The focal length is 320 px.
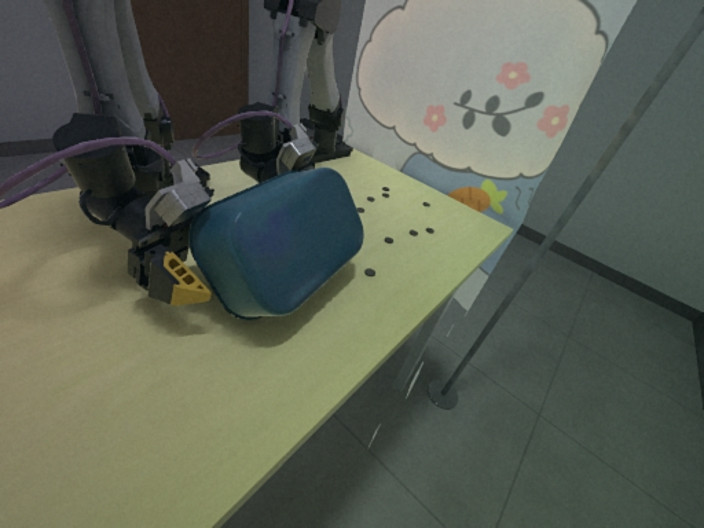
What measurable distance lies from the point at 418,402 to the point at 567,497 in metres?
0.535

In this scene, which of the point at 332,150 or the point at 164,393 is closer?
the point at 164,393

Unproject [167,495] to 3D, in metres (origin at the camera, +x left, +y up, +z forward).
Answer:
(0.154, -0.193, 0.270)

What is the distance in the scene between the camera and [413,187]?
0.892m

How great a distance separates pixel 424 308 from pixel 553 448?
3.559ft

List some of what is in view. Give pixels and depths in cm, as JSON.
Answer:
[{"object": "blue storage box", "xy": [237, 255], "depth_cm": 33.7}]

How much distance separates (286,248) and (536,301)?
1.884m

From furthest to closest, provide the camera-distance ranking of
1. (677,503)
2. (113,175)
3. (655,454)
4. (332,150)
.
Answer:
(655,454), (677,503), (332,150), (113,175)

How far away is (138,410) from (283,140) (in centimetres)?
48.5

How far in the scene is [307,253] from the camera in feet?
1.350

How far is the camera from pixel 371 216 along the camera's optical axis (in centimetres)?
71.7

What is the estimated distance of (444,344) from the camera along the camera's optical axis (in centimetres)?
146.7

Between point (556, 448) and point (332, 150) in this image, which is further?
point (556, 448)

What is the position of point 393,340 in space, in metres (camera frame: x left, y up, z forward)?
(-0.058, -0.106, 0.452)

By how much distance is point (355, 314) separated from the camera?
1.561ft

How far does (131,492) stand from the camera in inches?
10.52

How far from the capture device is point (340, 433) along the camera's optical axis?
1.067 m

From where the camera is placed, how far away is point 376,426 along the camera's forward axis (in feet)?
3.638
